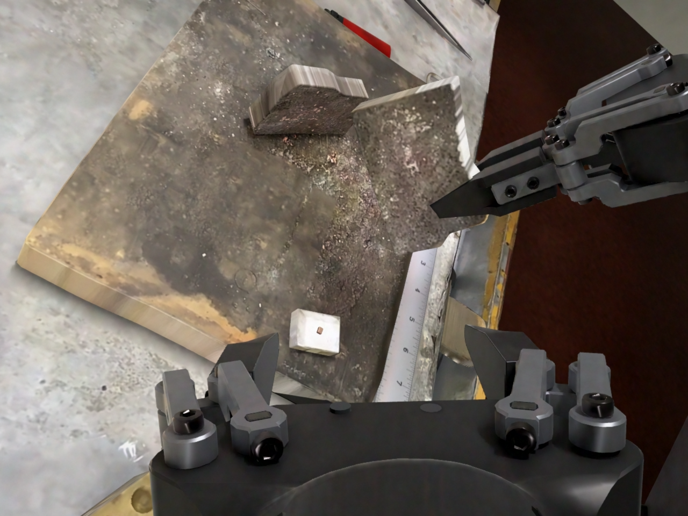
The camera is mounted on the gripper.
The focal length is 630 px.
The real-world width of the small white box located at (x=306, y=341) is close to 3 centimeters.
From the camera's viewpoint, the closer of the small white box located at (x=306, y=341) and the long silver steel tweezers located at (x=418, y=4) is the small white box.
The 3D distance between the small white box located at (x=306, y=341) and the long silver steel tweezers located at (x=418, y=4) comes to 40 centimeters.
